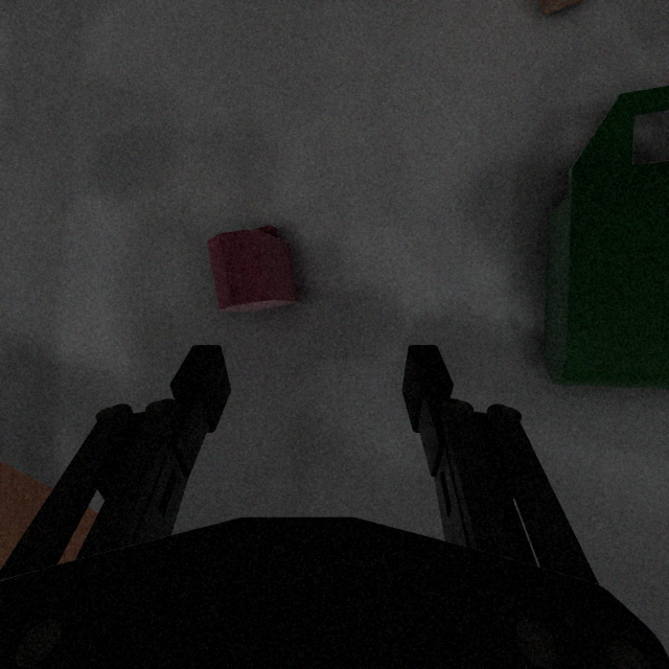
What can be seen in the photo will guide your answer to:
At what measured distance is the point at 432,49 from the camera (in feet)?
0.460

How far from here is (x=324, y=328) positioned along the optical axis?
16.3 cm

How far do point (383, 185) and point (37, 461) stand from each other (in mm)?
285

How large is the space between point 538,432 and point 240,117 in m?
0.200

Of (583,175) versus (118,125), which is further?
(118,125)

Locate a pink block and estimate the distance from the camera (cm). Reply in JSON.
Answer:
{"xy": [249, 267], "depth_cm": 13.4}

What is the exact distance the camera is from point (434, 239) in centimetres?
14.5

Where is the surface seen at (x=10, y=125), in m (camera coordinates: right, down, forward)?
(-0.208, -0.134, 0.217)

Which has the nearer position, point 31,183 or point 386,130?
point 386,130

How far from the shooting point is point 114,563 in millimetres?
48

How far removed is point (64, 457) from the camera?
0.224 meters

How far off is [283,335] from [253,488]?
0.085m

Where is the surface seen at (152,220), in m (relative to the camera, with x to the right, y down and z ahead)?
(-0.102, -0.064, 0.189)

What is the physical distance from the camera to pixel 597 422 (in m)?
0.132

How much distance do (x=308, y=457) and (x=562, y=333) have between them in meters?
0.123

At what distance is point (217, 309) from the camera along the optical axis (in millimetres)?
180

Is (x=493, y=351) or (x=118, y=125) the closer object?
(x=493, y=351)

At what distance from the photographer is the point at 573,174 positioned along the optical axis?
10.6 centimetres
